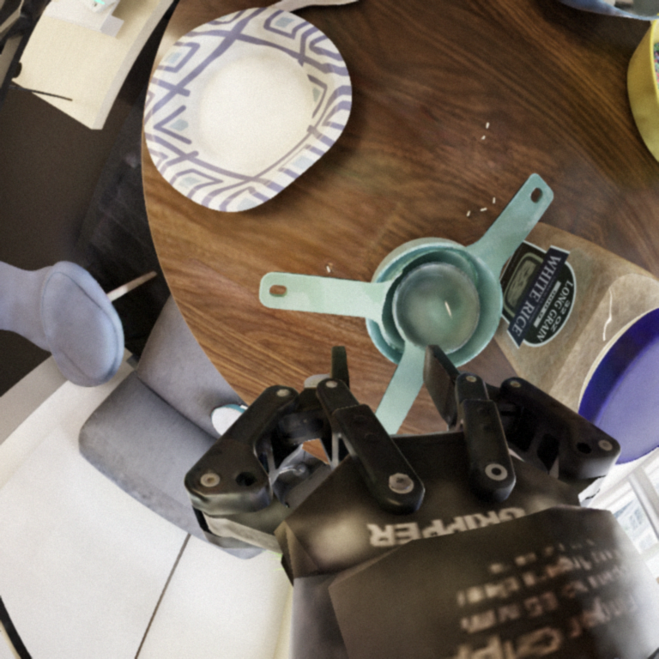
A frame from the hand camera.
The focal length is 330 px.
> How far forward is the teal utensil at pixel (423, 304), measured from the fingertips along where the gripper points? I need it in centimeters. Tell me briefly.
Roughly 7.8 cm.
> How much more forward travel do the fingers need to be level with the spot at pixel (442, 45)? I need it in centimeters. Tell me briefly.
Estimated 7.1 cm.
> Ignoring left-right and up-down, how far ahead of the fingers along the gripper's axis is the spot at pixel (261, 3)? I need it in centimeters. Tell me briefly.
The spot at pixel (261, 3): 8.3 cm.
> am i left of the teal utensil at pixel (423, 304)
yep
